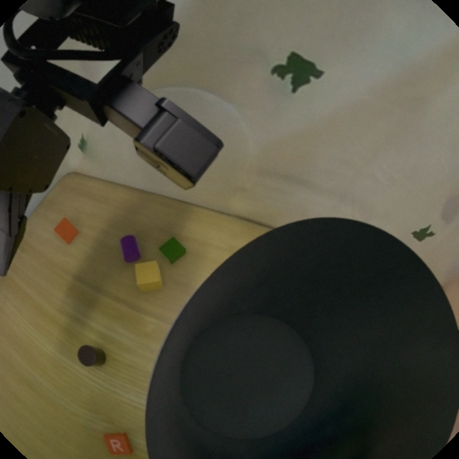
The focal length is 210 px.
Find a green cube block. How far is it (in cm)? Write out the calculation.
Position in the image: (167, 248)
Endpoints: (164, 257), (180, 243)
Size in pixels = √((180 − 164)² + (257 − 243)²) = 21 px
Physical size ≈ 3.2 cm
Depth = focal length × physical size ÷ size in pixels = 210 × 3.2 ÷ 21 = 32.0 cm
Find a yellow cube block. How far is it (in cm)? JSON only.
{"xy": [146, 274], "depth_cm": 25.9}
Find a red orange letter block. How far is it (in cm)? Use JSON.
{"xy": [122, 442], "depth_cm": 13.6}
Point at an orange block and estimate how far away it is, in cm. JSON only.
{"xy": [64, 226], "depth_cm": 28.6}
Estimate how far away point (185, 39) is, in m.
0.14
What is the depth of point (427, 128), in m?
0.15
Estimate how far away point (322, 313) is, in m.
0.20
